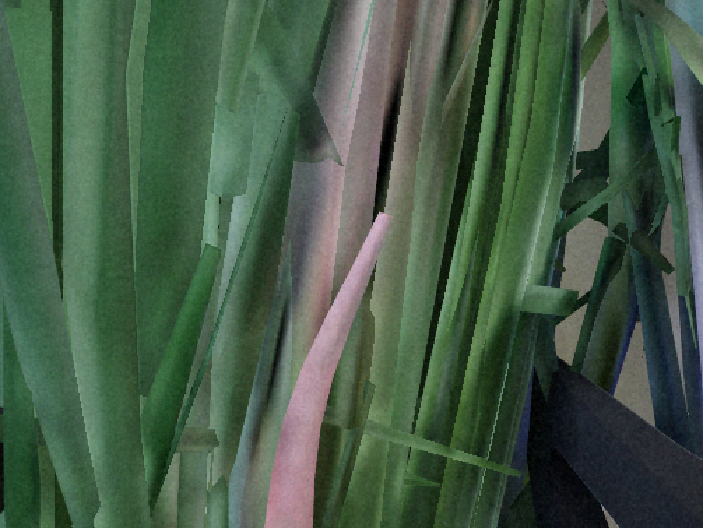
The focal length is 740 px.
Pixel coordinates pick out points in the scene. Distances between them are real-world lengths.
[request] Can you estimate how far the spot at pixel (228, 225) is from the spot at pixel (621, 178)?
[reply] ~0.049 m
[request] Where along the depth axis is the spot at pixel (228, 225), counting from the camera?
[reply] ~0.080 m
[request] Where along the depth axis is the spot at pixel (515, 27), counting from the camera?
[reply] ~0.084 m
